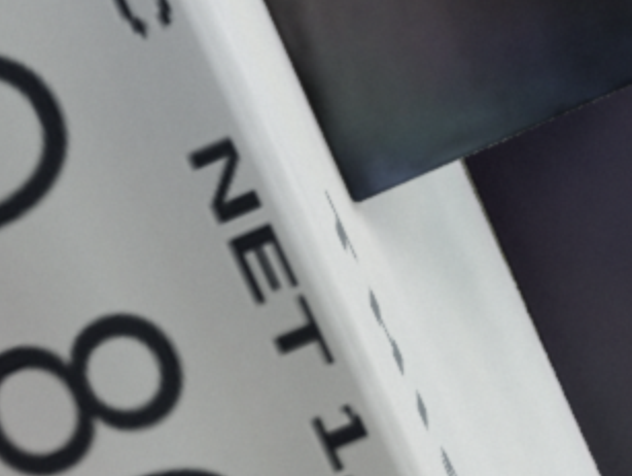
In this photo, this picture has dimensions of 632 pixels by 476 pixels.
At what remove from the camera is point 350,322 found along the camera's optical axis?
40.3cm

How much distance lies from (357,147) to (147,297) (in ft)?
0.216

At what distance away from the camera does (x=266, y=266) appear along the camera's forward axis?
0.395 m

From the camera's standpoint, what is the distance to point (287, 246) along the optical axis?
39.4 cm

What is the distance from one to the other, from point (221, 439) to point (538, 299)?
0.279 m

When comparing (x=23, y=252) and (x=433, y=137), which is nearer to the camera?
(x=23, y=252)

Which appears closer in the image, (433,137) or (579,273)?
(433,137)

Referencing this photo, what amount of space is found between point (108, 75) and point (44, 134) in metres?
0.012

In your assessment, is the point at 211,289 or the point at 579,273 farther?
the point at 579,273

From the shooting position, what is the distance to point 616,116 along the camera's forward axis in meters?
0.666

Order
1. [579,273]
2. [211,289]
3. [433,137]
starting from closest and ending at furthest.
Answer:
[211,289] < [433,137] < [579,273]

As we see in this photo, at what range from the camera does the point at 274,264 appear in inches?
15.55

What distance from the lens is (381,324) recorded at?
43.1 centimetres

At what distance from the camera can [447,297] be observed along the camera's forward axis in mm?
525

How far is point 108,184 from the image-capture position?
39.4 centimetres

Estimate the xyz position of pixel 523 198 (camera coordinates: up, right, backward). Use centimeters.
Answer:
(0.9, 4.6, -66.9)

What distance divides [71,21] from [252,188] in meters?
0.032

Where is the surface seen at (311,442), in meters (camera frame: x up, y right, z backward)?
(-0.027, -0.001, -0.400)

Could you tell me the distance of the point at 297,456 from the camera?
15.77 inches

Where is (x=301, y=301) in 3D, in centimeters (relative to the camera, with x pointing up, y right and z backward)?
(-0.8, -0.2, -39.6)

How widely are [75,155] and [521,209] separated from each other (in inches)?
11.28

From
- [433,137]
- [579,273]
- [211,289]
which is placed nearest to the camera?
[211,289]
